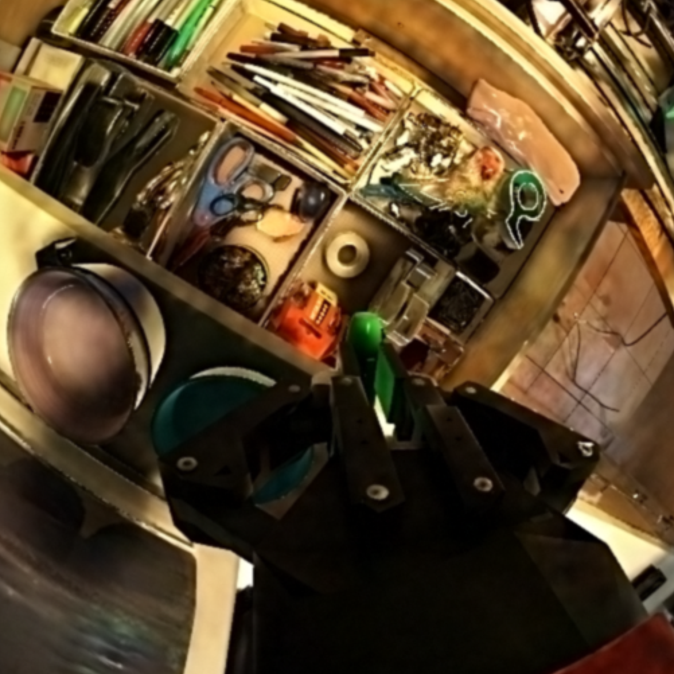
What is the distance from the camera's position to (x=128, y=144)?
1.077 feet

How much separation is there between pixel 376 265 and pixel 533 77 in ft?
0.945

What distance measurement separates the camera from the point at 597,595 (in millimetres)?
33

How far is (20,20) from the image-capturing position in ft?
0.665

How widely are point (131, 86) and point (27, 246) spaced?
9.73 inches

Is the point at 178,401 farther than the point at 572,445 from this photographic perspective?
Yes

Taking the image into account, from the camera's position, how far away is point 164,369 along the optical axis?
25.3 centimetres

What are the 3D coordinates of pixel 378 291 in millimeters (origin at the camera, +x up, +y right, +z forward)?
(57, 52, 450)

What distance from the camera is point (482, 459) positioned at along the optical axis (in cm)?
8.4

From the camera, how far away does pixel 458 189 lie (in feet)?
1.199

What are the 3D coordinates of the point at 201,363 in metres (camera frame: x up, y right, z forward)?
(-0.021, -0.099, 0.254)

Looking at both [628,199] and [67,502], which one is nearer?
[67,502]

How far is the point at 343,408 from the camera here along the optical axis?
10.3 centimetres

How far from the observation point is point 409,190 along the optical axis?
363 millimetres

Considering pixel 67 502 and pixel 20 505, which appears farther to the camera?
pixel 67 502

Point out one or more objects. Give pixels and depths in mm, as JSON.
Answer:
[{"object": "bowl", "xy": [102, 388], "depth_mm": 217}, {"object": "cup", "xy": [148, 323], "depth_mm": 202}]

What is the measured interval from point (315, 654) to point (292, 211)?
0.425 m

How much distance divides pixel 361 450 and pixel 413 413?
0.115ft
